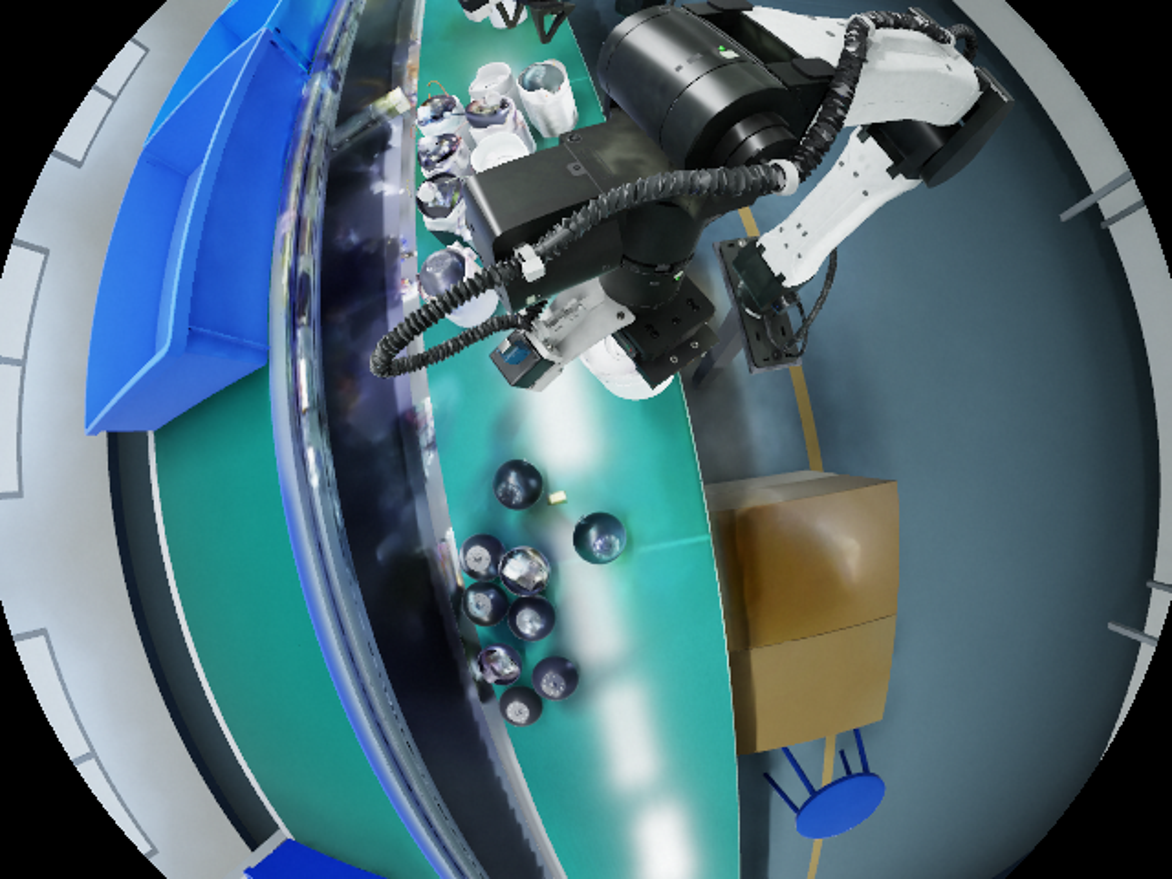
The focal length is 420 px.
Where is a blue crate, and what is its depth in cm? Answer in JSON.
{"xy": [158, 363], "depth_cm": 26.0}
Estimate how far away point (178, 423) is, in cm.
44.1
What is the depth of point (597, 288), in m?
0.268
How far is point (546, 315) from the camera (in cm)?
27.8
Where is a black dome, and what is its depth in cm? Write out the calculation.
Pixel: (607, 542)
Edge pixels: (573, 537), (625, 537)
Span in pixels = 625 − 573 = 52 px
Real span ≈ 7.0 cm
Depth = focal length × real span ÷ span in pixels = 420 × 7.0 ÷ 52 = 56.5 cm
